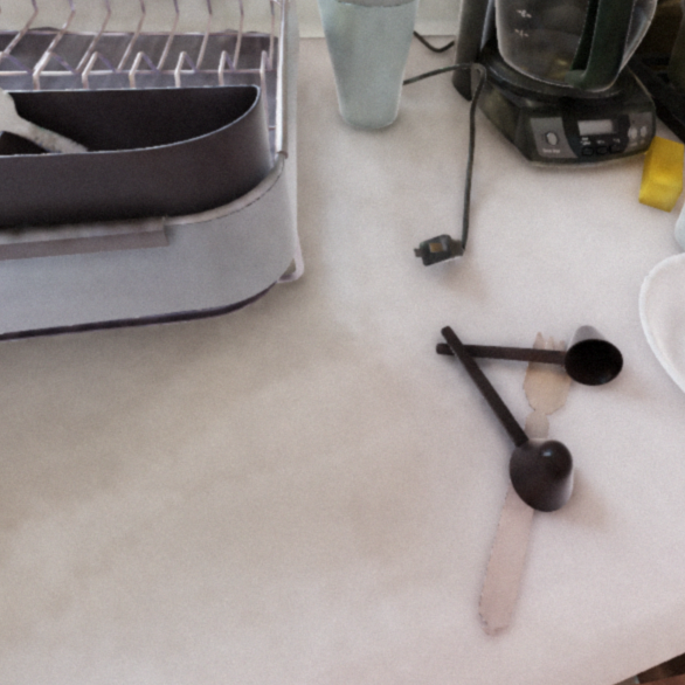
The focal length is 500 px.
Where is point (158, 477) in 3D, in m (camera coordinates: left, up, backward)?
(0.081, -0.053, -0.304)

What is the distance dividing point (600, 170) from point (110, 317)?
0.40m

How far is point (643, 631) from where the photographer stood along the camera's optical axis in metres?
0.25

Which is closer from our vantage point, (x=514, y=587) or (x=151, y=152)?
(x=151, y=152)

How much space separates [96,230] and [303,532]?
0.17m

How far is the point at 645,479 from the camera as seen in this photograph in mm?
276

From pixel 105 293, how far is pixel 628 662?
29.2 centimetres

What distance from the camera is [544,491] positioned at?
0.27 meters

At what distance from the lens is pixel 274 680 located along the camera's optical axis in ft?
0.85

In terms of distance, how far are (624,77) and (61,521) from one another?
1.780ft

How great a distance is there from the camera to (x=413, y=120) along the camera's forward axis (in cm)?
45.0

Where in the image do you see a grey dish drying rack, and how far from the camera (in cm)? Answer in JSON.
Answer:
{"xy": [260, 240], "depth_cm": 25.6}

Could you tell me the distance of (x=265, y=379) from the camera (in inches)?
12.81

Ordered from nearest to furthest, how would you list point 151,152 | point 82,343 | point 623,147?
point 151,152, point 82,343, point 623,147

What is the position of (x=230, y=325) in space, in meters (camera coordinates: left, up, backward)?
(0.062, 0.022, -0.345)

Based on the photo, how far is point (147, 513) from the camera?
297 mm

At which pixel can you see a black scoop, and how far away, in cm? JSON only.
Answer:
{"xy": [545, 481], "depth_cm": 26.1}

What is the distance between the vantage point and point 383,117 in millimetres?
432

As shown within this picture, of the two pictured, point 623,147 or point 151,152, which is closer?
point 151,152
